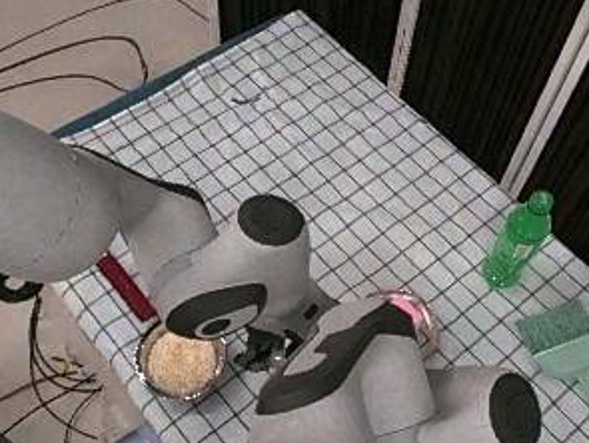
Operator: Depth of the steel bowl at (160, 328) from the viewer (feet)?
Robot: Roughly 3.5 feet.
Operator: Depth of the green brush at (578, 362) from the viewer (feet)?
Robot: Roughly 3.6 feet.
Operator: Depth of the green plastic bottle at (504, 272) from the viewer (feet)?
Robot: Roughly 3.6 feet.
Operator: Depth of pixel (444, 42) from the viewer (feet)?
Robot: Roughly 5.5 feet.
Operator: Depth of pixel (476, 196) from the viewer (feet)?
Robot: Roughly 4.1 feet.
